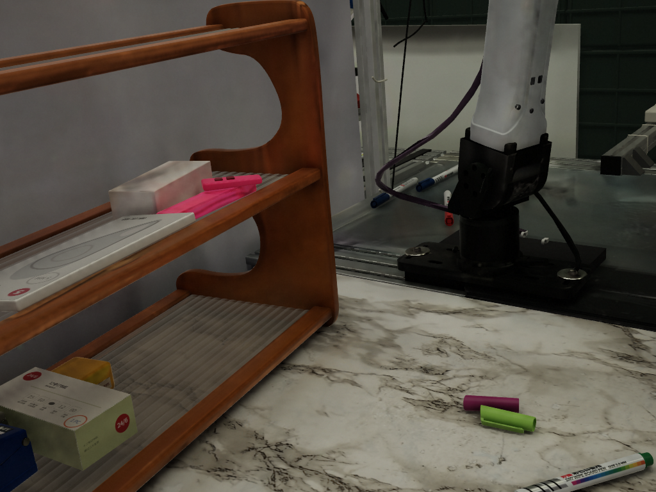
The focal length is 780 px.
Which is further into the scene, the green pen cap at <487, 416> or the marker at <447, 173>?
The marker
Is the brown wooden shelf rack at <208, 371> farther from the camera than the white pen at <602, 473>, or is it the other way around?
The brown wooden shelf rack
Ranking the small box at <59, 419> and pixel <14, 315> by distance from the camera, which comes out farther?
The small box at <59, 419>
Check whether the distance from the camera to pixel <450, 180> is below 62 inches.
Yep
Of the two, pixel <437, 186> and pixel <475, 328>, which is closest to the camera?
Pixel <475, 328>
depth check: pixel <495, 257> beyond pixel <424, 182>?
Nope
Estimate the camera's range to pixel <359, 284>.
34.5 inches
What's the 3D distance pixel <359, 284> to the green pen cap at <487, 416>?
12.3 inches
